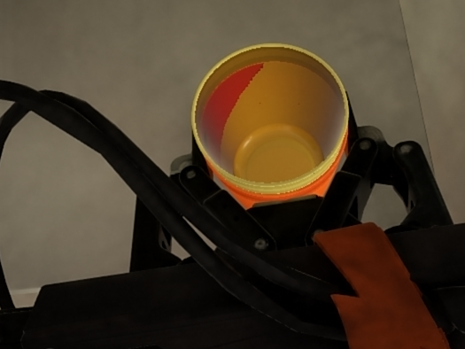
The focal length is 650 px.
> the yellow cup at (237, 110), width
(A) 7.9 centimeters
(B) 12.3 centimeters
A
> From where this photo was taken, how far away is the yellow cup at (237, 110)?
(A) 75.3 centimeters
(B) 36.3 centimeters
B
